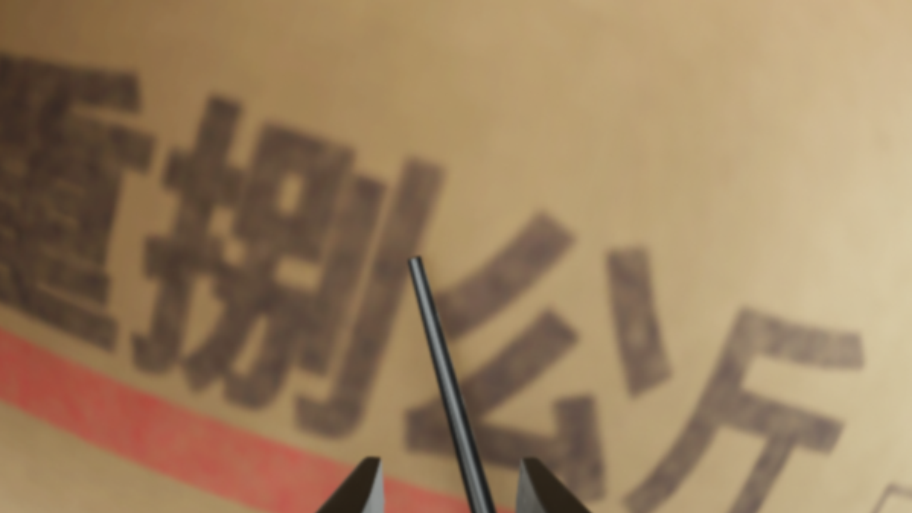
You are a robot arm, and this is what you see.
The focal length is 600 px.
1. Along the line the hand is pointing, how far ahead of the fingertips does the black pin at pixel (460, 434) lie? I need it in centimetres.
1.5 centimetres
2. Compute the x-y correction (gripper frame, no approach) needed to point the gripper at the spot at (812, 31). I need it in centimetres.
8.0 centimetres to the right and 8.5 centimetres up
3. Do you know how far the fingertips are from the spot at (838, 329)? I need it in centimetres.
9.8 centimetres
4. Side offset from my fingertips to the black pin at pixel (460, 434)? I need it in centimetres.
0.2 centimetres to the right
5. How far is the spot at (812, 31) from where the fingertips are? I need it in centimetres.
12.3 centimetres
